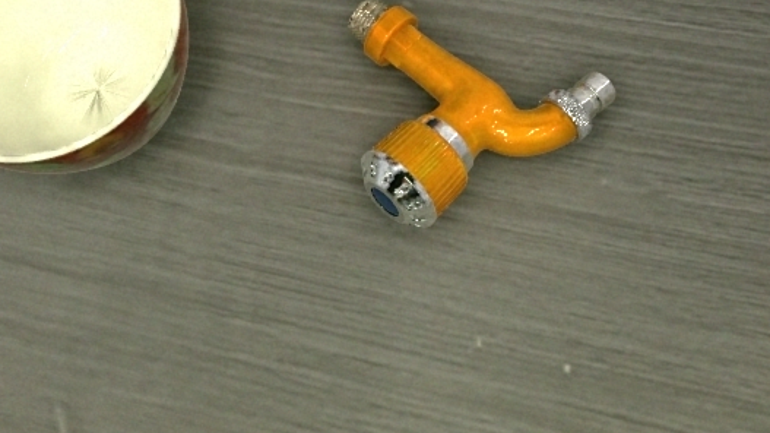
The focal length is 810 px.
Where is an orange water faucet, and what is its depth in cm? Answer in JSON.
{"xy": [415, 190], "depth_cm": 31.2}
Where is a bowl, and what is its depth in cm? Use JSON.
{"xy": [40, 19], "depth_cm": 38.6}
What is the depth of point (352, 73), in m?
0.378
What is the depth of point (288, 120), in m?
0.372
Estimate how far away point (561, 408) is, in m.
0.312
